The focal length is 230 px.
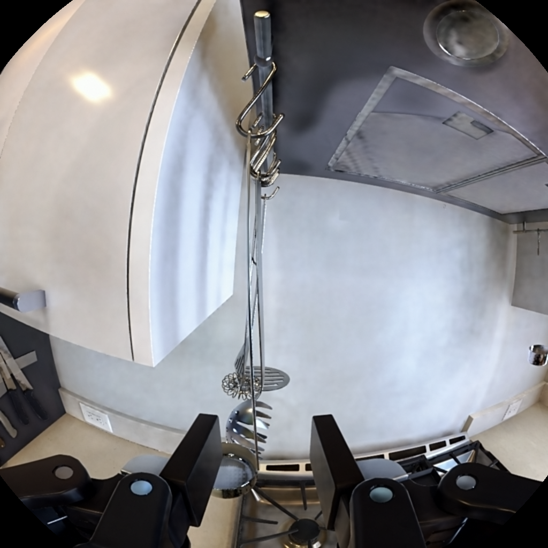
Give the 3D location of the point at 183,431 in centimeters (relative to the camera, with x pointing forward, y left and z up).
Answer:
(50.8, 24.8, -43.0)

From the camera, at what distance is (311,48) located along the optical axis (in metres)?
0.121

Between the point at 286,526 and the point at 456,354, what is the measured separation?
631mm

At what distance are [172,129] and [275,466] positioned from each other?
0.715m

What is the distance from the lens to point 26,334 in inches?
15.28

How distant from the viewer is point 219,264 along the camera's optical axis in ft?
1.140

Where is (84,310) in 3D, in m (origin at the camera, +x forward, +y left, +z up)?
(0.149, 0.158, -0.031)

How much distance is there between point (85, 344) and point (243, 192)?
39.8cm

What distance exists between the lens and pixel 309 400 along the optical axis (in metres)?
0.501

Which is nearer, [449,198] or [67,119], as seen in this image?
[67,119]

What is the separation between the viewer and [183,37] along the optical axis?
0.412ft

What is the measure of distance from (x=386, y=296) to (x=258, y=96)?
47.0 centimetres

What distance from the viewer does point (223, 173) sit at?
0.312 meters

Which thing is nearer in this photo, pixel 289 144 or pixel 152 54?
pixel 152 54

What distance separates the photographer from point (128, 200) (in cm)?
14.1

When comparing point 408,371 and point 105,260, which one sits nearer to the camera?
point 105,260

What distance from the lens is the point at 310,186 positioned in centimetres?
46.0
